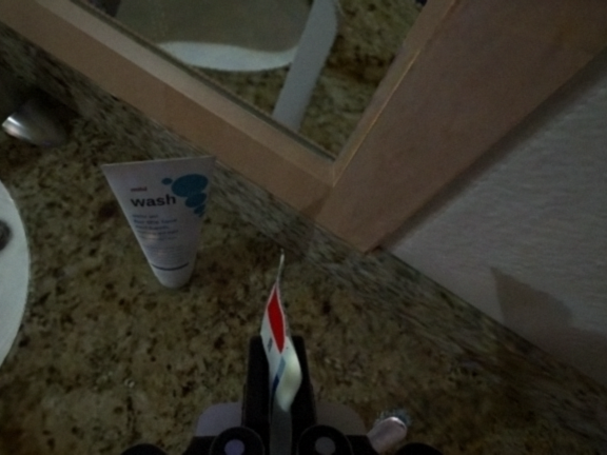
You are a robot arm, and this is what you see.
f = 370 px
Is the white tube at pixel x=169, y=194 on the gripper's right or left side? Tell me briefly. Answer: Left, as far as I can tell.
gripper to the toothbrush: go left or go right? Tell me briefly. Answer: It's right for the toothbrush.
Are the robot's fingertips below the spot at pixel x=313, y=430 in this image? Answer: No.
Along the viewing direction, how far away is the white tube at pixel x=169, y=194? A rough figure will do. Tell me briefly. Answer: I'd say 0.23 m.
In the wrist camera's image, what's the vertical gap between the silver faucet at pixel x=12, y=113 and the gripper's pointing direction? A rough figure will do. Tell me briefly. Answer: You need 0.07 m up.
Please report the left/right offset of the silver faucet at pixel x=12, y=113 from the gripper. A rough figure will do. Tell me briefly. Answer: That's 0.28 m to the left.
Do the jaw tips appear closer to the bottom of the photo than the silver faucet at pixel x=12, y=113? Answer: Yes.
